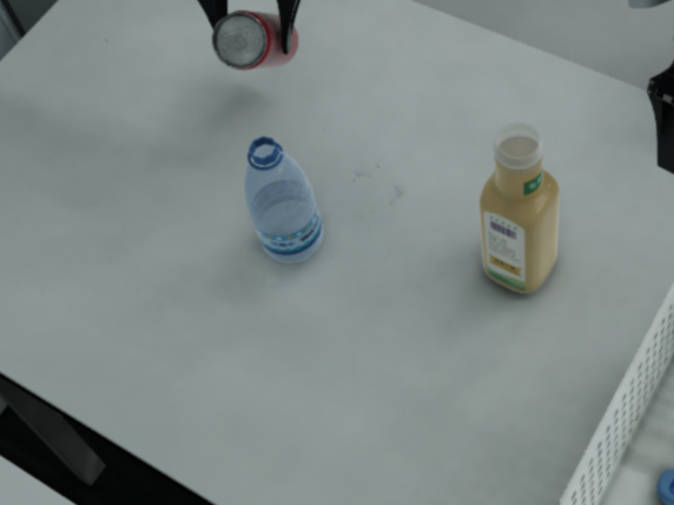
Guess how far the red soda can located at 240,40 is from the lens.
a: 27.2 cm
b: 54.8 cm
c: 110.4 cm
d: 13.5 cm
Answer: c
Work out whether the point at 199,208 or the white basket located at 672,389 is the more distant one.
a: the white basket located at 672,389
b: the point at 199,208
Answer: b
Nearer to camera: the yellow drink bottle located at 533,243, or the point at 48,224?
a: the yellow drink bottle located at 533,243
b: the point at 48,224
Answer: a
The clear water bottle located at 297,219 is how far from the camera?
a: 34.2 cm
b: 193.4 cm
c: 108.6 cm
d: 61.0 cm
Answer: c
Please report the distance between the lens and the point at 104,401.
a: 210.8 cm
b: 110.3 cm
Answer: b
